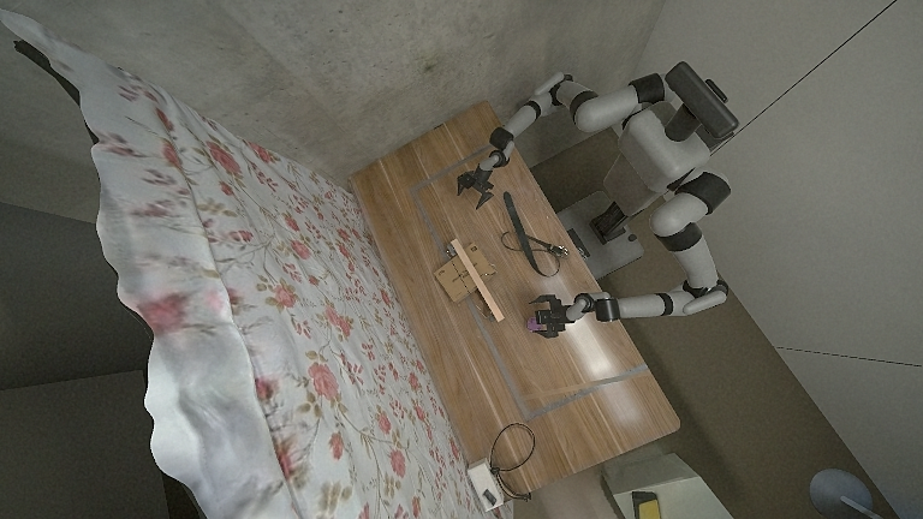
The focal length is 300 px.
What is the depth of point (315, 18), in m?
0.82
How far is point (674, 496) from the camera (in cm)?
148.1
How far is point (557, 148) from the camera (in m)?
2.08
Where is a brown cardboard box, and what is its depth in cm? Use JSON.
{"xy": [452, 282], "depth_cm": 118.5}
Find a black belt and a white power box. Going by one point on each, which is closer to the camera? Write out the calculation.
Black belt: at (533, 261), depth ≈ 118.3 cm
White power box: at (489, 484), depth ≈ 105.6 cm
Depths: 105.6 < 118.3
Closer to the camera: white power box
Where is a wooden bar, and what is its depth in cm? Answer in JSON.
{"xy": [459, 250], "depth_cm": 118.6}
